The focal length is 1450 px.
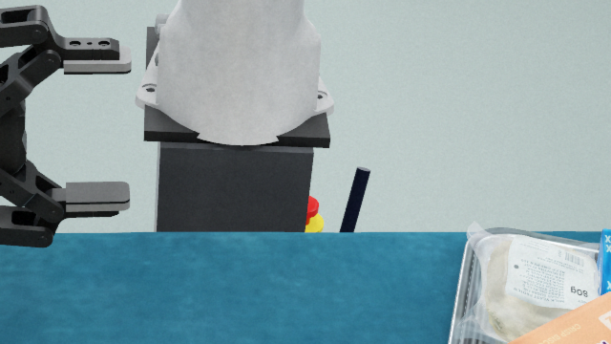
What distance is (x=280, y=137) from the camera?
1.324 metres

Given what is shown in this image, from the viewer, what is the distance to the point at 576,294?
1061 mm

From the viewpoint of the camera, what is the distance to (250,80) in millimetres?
1291

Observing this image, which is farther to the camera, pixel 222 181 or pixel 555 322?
pixel 222 181

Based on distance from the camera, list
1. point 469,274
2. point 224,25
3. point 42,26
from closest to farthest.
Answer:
point 42,26 < point 469,274 < point 224,25

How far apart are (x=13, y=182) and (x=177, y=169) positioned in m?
0.496

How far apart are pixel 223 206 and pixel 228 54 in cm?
15.3

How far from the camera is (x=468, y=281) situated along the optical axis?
3.763 feet

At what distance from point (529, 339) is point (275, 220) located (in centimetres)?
57.3

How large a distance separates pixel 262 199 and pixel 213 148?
71 millimetres

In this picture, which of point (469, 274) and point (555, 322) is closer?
point (555, 322)

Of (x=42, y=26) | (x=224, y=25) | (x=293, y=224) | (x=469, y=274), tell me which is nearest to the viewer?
(x=42, y=26)

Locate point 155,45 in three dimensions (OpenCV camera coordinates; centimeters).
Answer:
(-15.0, -12.6, 144.6)

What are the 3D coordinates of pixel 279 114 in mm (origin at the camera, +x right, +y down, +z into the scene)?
(-24, -53, 1319)

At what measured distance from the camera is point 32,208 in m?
0.847

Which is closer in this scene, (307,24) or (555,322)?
(555,322)

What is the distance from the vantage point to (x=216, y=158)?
51.94 inches

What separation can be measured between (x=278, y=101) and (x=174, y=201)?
136mm

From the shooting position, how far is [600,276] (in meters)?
1.135

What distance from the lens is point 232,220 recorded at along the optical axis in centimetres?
135.8

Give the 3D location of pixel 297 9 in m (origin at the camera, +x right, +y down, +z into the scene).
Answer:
(-0.007, -0.145, 1.288)

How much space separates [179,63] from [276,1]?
0.112 metres

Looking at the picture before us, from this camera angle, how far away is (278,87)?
4.289 ft
